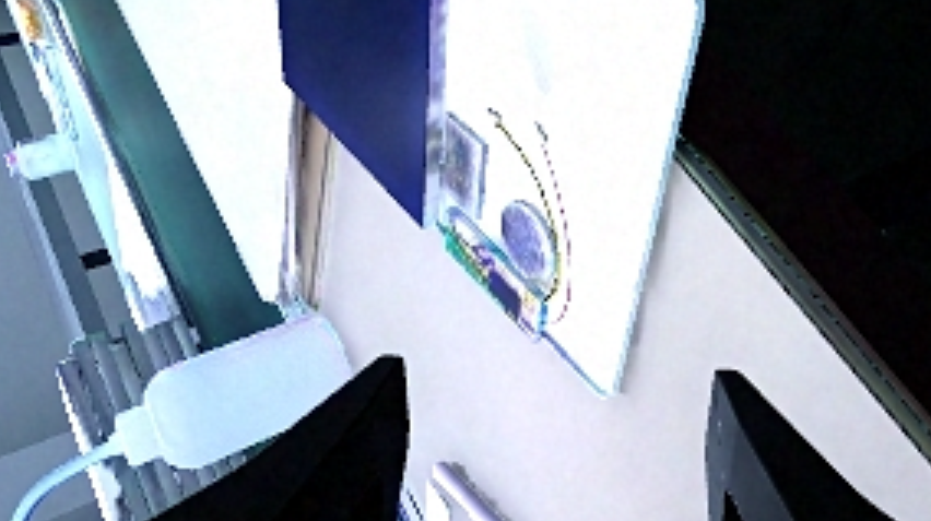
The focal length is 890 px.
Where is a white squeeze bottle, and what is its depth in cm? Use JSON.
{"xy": [231, 378], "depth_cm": 49.6}
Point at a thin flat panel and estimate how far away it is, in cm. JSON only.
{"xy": [319, 142], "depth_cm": 46.1}
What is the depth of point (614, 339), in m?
0.29
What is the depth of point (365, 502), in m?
0.10
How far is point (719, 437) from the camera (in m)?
0.10
